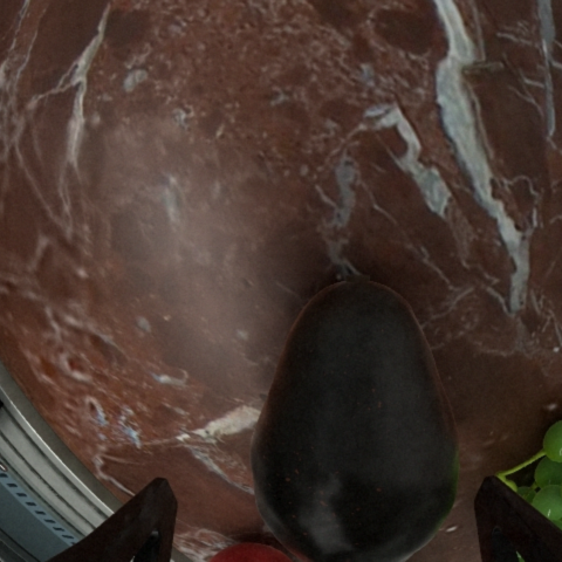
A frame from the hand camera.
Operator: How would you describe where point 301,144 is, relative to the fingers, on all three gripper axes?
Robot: I'd say 0.7 cm to the left, 8.8 cm up and 4.6 cm forward.
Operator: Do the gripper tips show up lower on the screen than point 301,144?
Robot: Yes.
